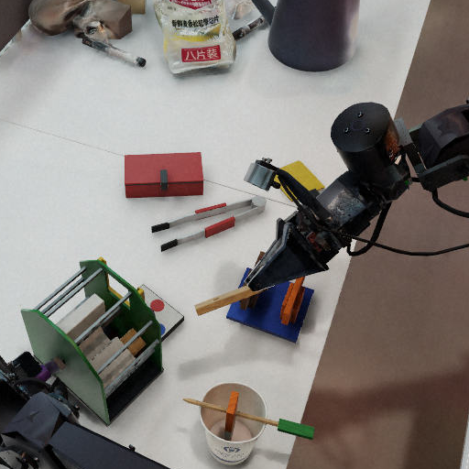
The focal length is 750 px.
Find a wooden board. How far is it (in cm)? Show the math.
Pixel: (213, 304)
Edge pixels: (196, 310), (250, 290)
Size in pixels = √((250 - 196)² + (310 - 290)²) = 58 px
True size ≈ 6.1 cm
Distance = focal length · true size / size in pixels = 750 · 6.1 / 58 = 78.9 cm
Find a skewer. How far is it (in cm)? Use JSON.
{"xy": [309, 432], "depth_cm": 79.6}
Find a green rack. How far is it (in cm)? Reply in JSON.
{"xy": [64, 349], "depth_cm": 83.8}
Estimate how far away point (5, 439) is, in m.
0.66
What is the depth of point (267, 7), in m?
1.36
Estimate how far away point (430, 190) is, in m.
0.78
